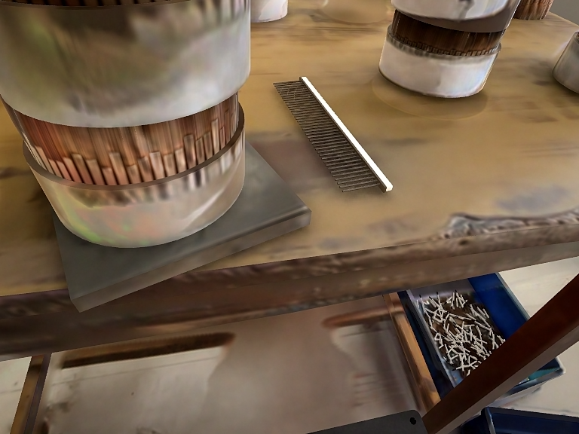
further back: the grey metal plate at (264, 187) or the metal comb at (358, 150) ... The metal comb.
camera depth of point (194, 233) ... 170 millimeters.
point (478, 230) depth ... 199 millimeters.
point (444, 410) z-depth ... 703 millimeters.
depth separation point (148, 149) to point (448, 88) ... 171 millimeters.
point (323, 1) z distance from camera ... 491 millimeters.
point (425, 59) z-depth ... 289 millimeters.
